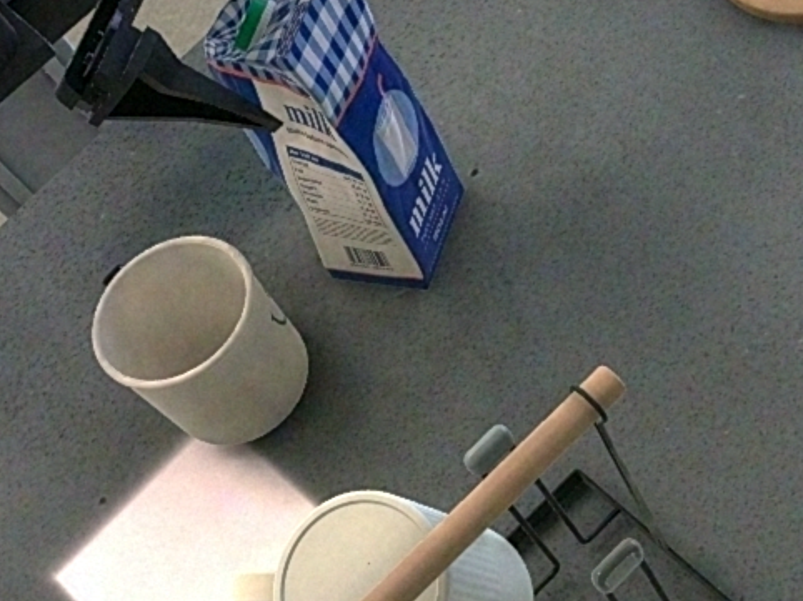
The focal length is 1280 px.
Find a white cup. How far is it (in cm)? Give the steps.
Pixel: (170, 325)
Opposite edges: (134, 258), (261, 435)
Span in pixels = √((261 − 134)² + (435 − 258)²) = 218 px
Actual span ≈ 12.1 cm
Distance = focal length × actual span / span in pixels = 1280 × 12.1 / 218 = 71.0 cm
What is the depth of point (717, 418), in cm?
68.6
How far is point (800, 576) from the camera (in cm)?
63.7
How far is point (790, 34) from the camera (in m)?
0.787
